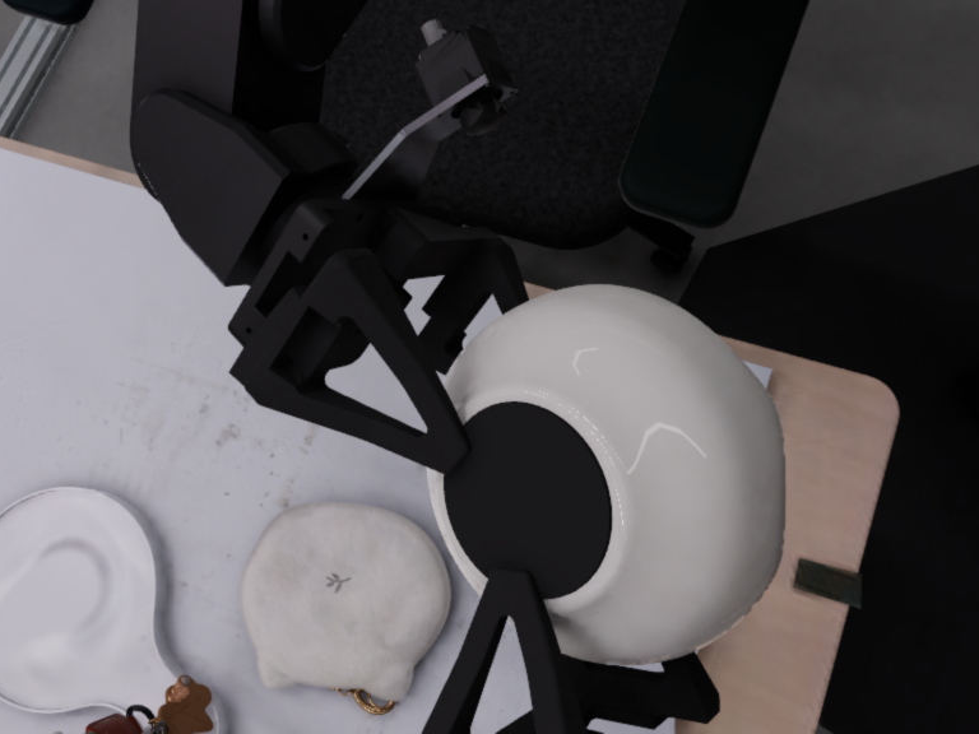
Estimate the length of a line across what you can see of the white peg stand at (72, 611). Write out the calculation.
Physical size ≈ 16.7 cm
Edges: (69, 711), (76, 486)
Size in the image = √((76 − 69)² + (711 − 486)²) = 225 px
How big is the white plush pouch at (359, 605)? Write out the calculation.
Physical size ≈ 15.1 cm
Edges: (241, 577), (442, 626)
Size in the image = √((442 − 241)² + (626 − 577)²) = 207 px
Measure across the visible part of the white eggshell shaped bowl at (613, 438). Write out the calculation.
Physical size ≈ 12.9 cm
Edges: (606, 284), (606, 663)
Size in the image = 663 − 284 = 379 px
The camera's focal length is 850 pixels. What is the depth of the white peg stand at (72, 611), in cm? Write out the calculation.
Distance = focal length × physical size ÷ size in the image = 850 × 16.7 ÷ 225 = 63.1 cm
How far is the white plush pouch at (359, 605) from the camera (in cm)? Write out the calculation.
Distance = focal length × physical size ÷ size in the image = 850 × 15.1 ÷ 207 = 62.0 cm
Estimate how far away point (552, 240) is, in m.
0.909
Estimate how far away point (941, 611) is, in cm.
90.6
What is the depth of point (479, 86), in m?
0.300
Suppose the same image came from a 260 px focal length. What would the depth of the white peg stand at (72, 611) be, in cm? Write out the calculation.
Distance = focal length × physical size ÷ size in the image = 260 × 16.7 ÷ 225 = 19.3 cm
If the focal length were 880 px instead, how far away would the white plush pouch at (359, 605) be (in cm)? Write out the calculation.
Distance = focal length × physical size ÷ size in the image = 880 × 15.1 ÷ 207 = 64.2 cm
